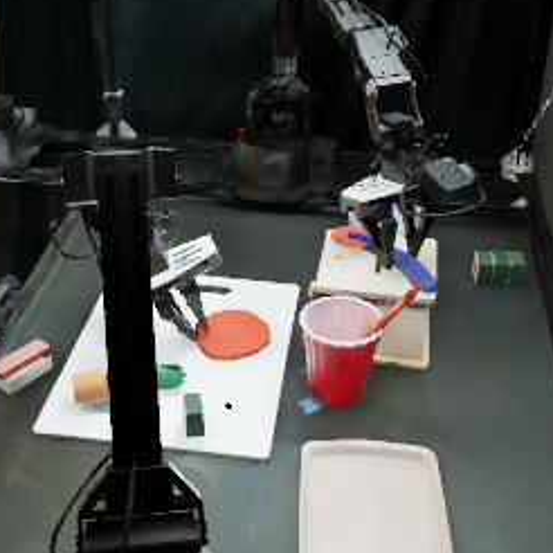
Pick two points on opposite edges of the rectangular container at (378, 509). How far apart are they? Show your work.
True span ≈ 15.1 cm
Edge pixels: (299, 526), (447, 526)
Apparent span = 447 − 299 = 148 px
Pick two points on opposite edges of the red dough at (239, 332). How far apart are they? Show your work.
True span ≈ 10.2 cm
Edge pixels: (195, 341), (269, 327)
Apparent span = √((269 − 195)² + (341 − 327)²) = 75 px
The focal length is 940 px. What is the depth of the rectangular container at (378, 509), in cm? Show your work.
Distance = focal length × true span / apparent span = 940 × 15.1 / 148 = 95.9 cm
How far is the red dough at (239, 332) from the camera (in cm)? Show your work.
Distance = focal length × true span / apparent span = 940 × 10.2 / 75 = 127.8 cm
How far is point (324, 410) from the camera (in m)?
1.132
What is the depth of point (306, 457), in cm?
104.8
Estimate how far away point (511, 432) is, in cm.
109.6
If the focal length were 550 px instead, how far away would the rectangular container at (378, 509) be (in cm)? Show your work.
Distance = focal length × true span / apparent span = 550 × 15.1 / 148 = 56.1 cm
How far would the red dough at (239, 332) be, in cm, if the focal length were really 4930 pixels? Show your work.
Distance = focal length × true span / apparent span = 4930 × 10.2 / 75 = 670.5 cm
